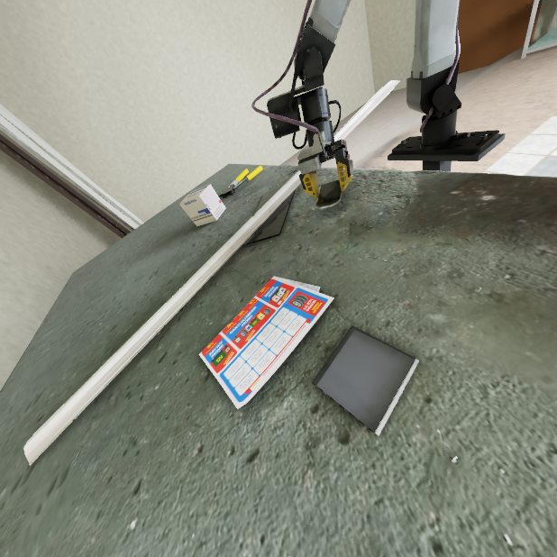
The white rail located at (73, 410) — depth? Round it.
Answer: 41 centimetres
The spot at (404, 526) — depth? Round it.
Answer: 17 centimetres
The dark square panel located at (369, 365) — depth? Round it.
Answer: 25 centimetres
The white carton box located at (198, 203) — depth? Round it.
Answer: 80 centimetres
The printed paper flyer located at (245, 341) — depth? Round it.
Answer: 36 centimetres
